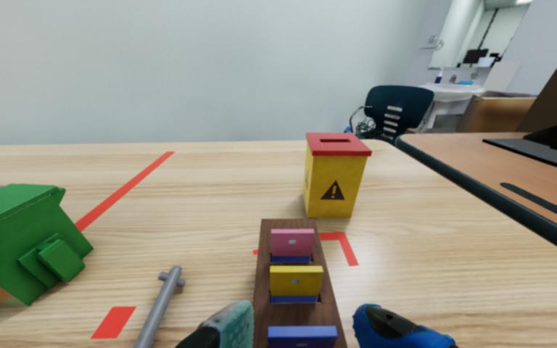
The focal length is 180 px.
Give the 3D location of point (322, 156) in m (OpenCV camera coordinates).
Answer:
(0.046, -0.018, 0.186)

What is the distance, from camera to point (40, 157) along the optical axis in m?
0.390

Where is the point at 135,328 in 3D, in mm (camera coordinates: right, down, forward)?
(-106, 115, 132)

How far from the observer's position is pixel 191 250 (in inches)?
7.44

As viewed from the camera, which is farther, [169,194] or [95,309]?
[169,194]

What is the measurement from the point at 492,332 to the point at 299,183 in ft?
0.761

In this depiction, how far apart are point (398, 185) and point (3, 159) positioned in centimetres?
79.3

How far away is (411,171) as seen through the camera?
0.334 m

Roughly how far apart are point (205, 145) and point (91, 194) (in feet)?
0.756

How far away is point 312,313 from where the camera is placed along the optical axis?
9.3 centimetres

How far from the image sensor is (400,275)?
0.542 feet

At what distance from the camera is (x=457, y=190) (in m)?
0.282

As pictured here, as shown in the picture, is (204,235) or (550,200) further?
(550,200)

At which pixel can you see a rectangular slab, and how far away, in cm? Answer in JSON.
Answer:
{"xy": [294, 284], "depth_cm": 9.1}

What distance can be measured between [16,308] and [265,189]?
251 millimetres

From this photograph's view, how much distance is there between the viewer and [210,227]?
217mm

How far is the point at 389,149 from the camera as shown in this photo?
0.425 m

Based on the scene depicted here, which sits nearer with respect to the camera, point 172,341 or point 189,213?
point 172,341
